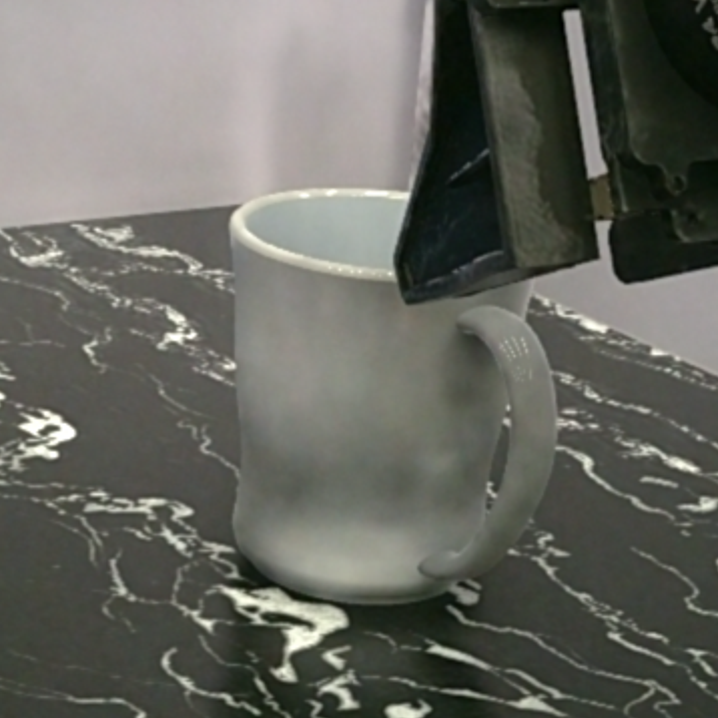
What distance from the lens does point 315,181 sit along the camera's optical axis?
3.730 feet

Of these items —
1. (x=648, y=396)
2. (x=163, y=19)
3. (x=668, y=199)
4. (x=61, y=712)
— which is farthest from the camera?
(x=163, y=19)

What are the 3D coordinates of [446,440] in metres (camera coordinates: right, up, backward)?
(0.023, -0.021, -0.680)

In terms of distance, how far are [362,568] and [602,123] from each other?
20.9 centimetres

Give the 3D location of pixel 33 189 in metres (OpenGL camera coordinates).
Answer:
(-0.133, 0.069, -1.050)

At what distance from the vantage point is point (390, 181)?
116.2 centimetres

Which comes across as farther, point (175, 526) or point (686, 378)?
point (686, 378)

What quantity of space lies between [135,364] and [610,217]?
38.1cm

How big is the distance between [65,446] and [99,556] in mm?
86

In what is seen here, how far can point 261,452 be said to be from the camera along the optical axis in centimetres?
69.3

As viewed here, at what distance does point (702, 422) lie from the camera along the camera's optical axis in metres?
0.865

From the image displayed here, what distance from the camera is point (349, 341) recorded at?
26.15 inches

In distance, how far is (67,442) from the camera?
79.6cm

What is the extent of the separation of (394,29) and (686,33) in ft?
2.105

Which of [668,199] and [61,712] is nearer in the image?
[668,199]

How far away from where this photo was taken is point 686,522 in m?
0.777

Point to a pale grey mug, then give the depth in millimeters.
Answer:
[337, 458], 678 millimeters

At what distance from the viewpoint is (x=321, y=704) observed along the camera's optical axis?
0.638 m
